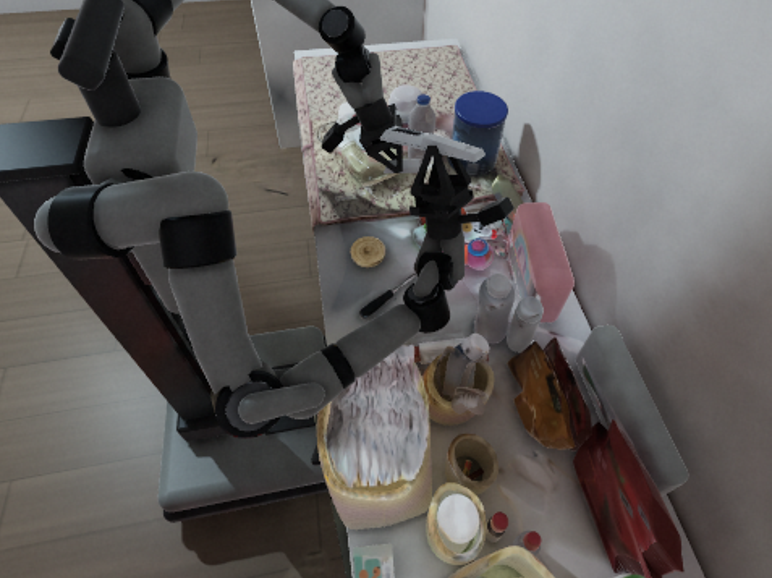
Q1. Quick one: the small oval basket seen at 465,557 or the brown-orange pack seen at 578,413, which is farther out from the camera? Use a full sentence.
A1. Of the brown-orange pack seen at 578,413 and the small oval basket seen at 465,557, the more distant from the viewpoint is the brown-orange pack.

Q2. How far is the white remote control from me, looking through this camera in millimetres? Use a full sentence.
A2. The distance between the camera and the white remote control comes out to 811 millimeters.

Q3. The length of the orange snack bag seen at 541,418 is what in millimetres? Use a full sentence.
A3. A ruler laid along the orange snack bag seen at 541,418 would read about 174 millimeters.

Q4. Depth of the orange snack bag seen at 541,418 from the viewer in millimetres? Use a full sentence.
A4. The camera is separated from the orange snack bag seen at 541,418 by 882 millimeters.

